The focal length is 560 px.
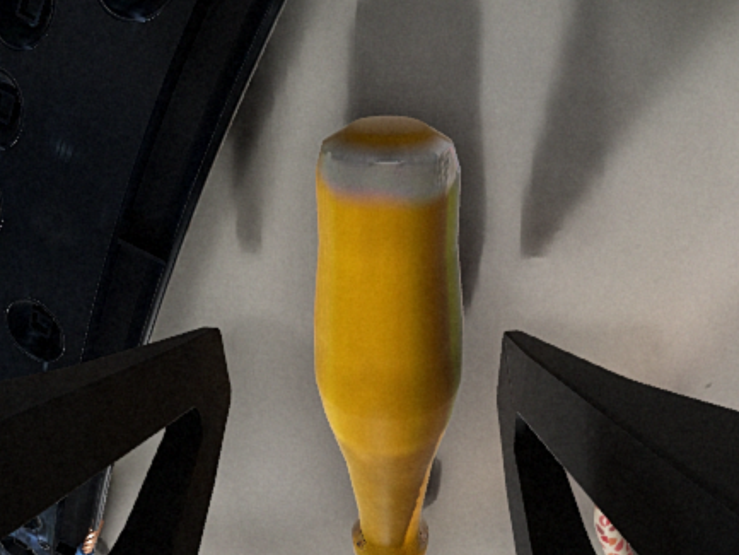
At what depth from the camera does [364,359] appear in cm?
7.9

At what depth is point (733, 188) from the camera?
0.291 ft

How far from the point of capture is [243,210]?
0.097m

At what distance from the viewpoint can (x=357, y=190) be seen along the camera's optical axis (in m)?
0.068

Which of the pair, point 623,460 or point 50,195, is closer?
point 623,460

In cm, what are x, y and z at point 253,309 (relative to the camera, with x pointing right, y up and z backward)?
(-2.2, -0.6, -10.6)

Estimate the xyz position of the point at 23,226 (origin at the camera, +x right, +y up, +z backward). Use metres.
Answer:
(-0.064, 0.008, -0.089)

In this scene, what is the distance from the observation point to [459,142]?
8.9cm

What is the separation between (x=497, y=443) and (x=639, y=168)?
6.5cm

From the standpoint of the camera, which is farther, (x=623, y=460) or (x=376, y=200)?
(x=376, y=200)

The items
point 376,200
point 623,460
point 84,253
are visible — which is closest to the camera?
point 623,460

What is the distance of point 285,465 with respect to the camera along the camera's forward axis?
12.4cm

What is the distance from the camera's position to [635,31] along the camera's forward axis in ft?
0.257

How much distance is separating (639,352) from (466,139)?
5.8 cm

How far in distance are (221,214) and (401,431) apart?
1.92 inches

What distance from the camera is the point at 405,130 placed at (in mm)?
70

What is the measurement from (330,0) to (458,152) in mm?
33
